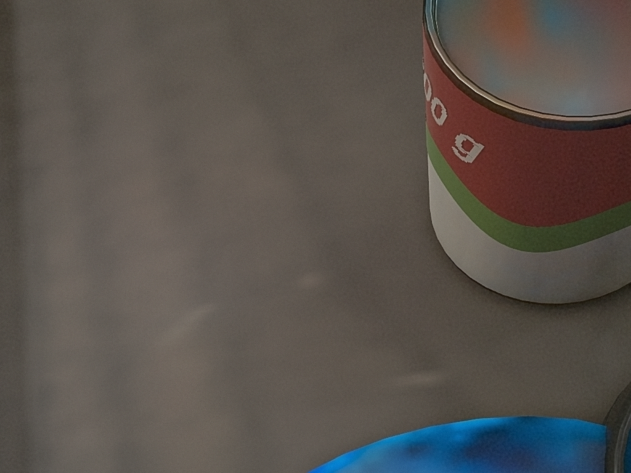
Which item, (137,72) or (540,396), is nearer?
(540,396)

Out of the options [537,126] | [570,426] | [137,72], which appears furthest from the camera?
[137,72]

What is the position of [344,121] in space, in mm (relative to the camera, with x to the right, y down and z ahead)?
(9, -35, 424)

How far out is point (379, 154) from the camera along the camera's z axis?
1.372ft

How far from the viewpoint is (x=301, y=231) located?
40.9 cm

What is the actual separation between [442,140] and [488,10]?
0.037 metres

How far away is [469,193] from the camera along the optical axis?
1.145 ft

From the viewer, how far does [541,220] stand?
0.344m

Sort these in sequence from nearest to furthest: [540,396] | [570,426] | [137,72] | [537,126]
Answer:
[537,126]
[570,426]
[540,396]
[137,72]

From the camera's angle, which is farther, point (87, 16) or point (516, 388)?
point (87, 16)

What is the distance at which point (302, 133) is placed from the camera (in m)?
0.424

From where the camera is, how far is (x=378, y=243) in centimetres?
40.5

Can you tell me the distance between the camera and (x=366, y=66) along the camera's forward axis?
0.432m

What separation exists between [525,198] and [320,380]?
0.087 m

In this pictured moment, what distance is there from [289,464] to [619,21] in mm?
148

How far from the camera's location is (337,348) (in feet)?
1.287

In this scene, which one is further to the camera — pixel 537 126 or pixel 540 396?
pixel 540 396

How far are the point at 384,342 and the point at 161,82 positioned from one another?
0.112 m

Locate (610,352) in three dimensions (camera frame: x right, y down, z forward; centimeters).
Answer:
(8.1, 3.2, 38.4)

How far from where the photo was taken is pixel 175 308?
1.319 ft

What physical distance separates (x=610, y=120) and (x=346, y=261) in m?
0.121

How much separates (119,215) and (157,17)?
0.232 ft

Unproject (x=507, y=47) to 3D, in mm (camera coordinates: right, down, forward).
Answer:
(43, -42, 315)
